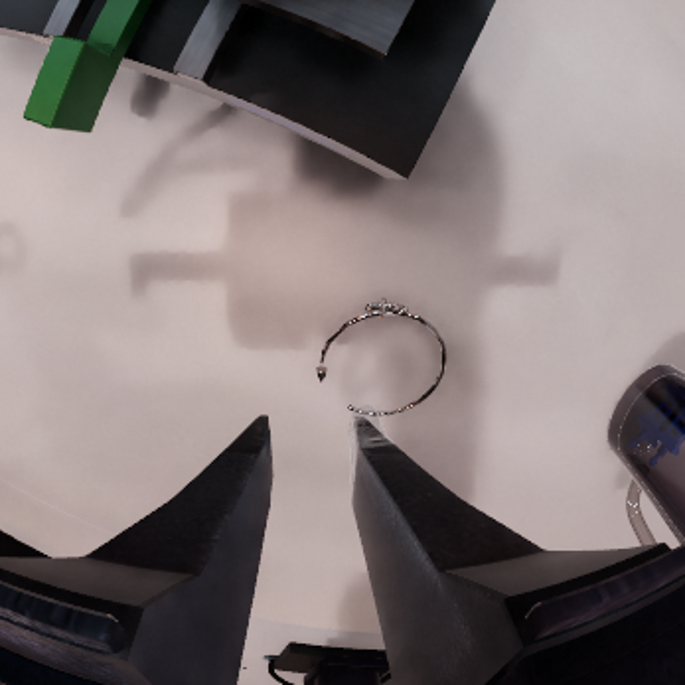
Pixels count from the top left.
Q: Hey, which is nearer the camera, the spot at (154, 403) or the toy printer @ (271, 4)? Use a full sentence.
A: When the spot at (154, 403) and the toy printer @ (271, 4) are compared by distance to the camera, the closer is the toy printer @ (271, 4).
Q: I'm trying to figure out if the spot at (93, 103) or the spot at (423, 293) is closer to the camera. Which? Use a full sentence.
A: In this photo, of the spot at (93, 103) and the spot at (423, 293), the one closer to the camera is the spot at (93, 103).
Q: Could you estimate how far the open jewellery ring @ (383, 308) is from the camera? Use a full sentence.
A: In camera coordinates, the open jewellery ring @ (383, 308) has a depth of 15.1 centimetres.
Q: Check whether the distance from the camera to the spot at (401, 237) exceeds 9 centimetres.
A: Yep
Q: Can you tell how far the spot at (212, 338) is from the camera? Use a full sentence.
A: From the viewpoint of this photo, the spot at (212, 338) is 16.1 centimetres away.
Q: So how far is the toy printer @ (271, 4) from the open jewellery ring @ (383, 308)? Use a full sentence.
A: A string stretched from the toy printer @ (271, 4) to the open jewellery ring @ (383, 308) would measure 11.1 centimetres.
